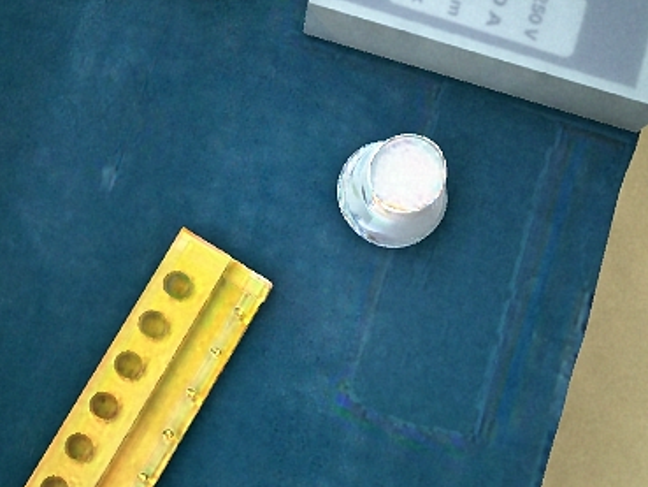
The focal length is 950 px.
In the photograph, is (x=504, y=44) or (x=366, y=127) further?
(x=366, y=127)

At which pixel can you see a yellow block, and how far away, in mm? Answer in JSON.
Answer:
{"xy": [144, 428], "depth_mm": 643}

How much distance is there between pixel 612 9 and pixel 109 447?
17.40 inches

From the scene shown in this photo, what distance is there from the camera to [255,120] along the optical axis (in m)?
0.68

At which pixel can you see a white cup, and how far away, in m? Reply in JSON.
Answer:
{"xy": [404, 194], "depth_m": 0.590}

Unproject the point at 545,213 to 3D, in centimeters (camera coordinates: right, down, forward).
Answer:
(15.8, -2.1, 67.7)

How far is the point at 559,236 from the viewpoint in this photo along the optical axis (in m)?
0.68

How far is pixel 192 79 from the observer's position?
68.3 cm

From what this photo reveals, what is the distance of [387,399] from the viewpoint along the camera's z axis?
0.66 meters

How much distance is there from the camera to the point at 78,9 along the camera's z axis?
68.7cm

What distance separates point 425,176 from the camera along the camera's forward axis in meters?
0.59

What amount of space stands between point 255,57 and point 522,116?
19.7 cm

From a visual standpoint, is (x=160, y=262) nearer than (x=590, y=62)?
No

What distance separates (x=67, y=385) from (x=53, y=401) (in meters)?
0.01

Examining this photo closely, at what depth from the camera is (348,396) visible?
65.9 cm

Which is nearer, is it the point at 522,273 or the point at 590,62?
the point at 590,62

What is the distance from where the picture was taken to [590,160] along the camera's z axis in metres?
0.68

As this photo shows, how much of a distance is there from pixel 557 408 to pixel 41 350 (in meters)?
0.36

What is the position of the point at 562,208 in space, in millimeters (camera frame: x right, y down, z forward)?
(170, -25, 677)
